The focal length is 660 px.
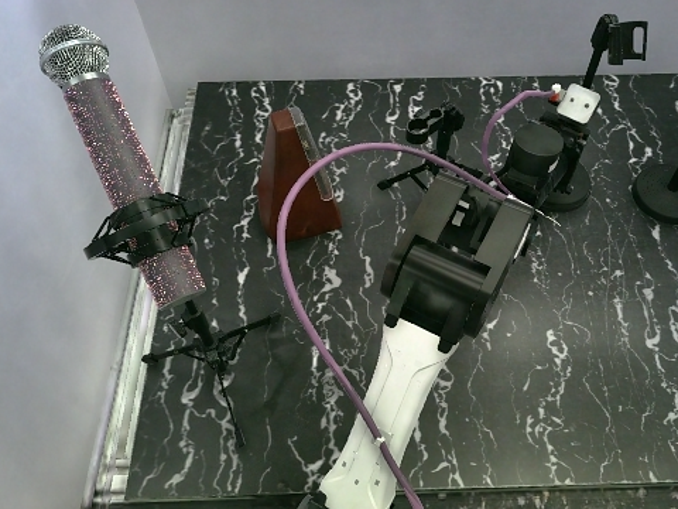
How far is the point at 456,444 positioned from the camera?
0.79 m

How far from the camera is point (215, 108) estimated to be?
1127 mm

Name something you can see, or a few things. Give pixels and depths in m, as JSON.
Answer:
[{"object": "black tripod stand", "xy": [454, 120], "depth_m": 0.820}, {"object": "black round base stand", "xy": [622, 43], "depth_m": 0.766}, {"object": "glittery pink microphone", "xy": [109, 120], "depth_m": 0.509}]

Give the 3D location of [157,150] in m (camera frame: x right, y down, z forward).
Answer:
(-0.307, -0.176, 1.133)

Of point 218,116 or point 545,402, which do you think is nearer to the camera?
point 545,402

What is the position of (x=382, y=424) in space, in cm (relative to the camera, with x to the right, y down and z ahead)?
(3.8, 14.9, 57.2)

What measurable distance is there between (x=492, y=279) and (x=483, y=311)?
2.7 centimetres

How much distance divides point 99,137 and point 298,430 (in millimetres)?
446

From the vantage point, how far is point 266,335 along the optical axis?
0.88 metres

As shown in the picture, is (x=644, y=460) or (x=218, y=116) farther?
(x=218, y=116)

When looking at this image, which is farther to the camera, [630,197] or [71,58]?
[630,197]

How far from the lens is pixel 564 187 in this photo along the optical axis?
881 mm

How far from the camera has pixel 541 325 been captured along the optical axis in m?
0.87

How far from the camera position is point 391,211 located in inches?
38.86

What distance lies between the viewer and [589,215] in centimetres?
96.5

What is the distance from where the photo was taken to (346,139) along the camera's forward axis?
3.522 feet

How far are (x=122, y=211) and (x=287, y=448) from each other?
0.41 m

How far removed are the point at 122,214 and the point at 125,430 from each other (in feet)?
1.45
